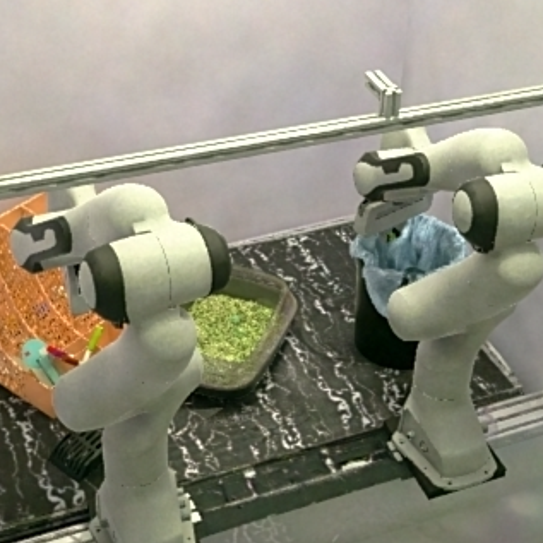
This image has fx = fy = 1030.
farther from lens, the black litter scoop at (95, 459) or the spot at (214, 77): the spot at (214, 77)
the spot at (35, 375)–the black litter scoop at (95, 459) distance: 0.25 metres
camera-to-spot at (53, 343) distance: 2.33 metres
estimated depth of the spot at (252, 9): 2.32 metres
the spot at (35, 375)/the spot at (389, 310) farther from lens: the spot at (35, 375)
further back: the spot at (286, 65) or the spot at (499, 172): the spot at (286, 65)
